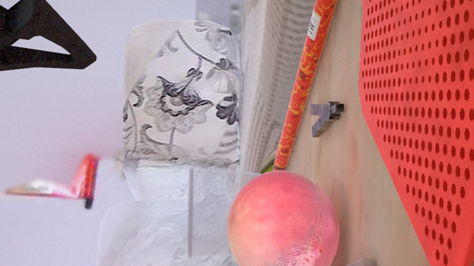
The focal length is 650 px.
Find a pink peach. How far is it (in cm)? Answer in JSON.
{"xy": [276, 245], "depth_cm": 37.6}
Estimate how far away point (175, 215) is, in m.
2.030
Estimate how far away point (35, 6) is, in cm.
36.3
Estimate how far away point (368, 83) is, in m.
0.320
